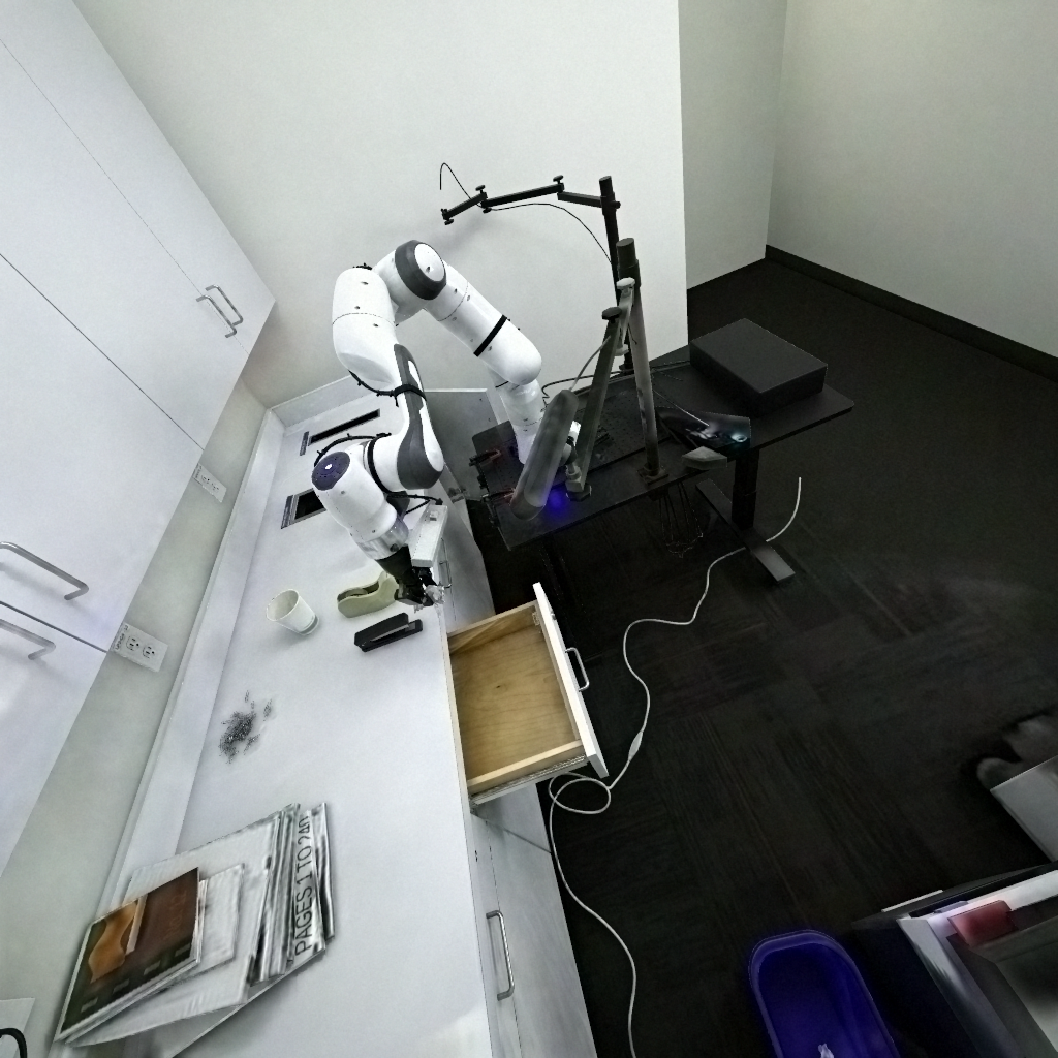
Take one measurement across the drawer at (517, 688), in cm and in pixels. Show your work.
Actual span ≈ 38.1 cm
Opposite edges: (501, 612), (537, 782)
Span in the image = √((537 − 501)² + (782 − 612)²) = 174 px
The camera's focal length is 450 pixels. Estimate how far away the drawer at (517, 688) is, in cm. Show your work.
Depth = focal length × actual span ÷ span in the image = 450 × 38.1 ÷ 174 = 98.5 cm
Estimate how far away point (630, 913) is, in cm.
128.5
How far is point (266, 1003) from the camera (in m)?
0.694
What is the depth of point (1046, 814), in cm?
105.4
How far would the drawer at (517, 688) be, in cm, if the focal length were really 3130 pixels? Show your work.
Depth = focal length × actual span ÷ span in the image = 3130 × 38.1 ÷ 174 = 685.4 cm
